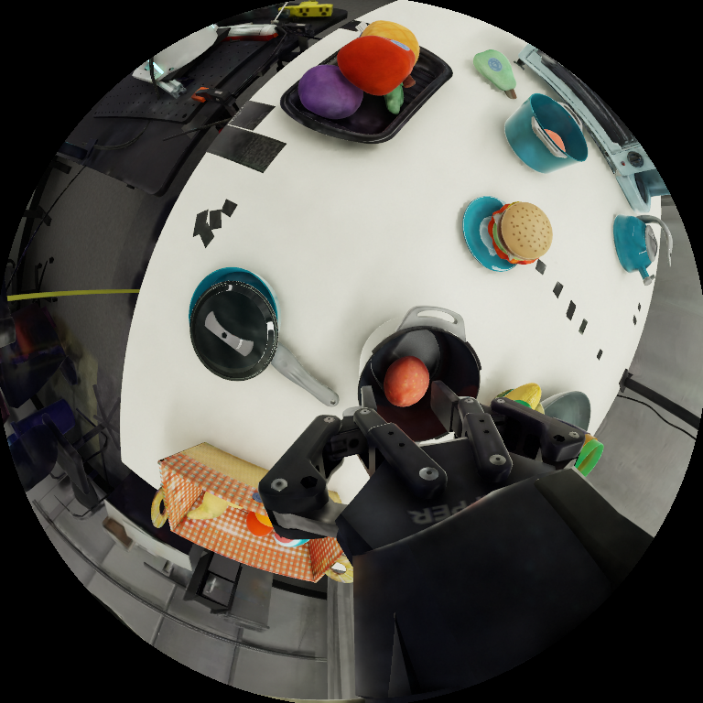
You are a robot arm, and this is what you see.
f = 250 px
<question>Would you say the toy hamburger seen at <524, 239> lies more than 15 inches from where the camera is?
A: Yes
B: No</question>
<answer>B: No</answer>
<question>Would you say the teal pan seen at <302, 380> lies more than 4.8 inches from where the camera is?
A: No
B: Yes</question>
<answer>B: Yes</answer>
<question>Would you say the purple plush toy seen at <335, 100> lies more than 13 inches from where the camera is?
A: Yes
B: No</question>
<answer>B: No</answer>
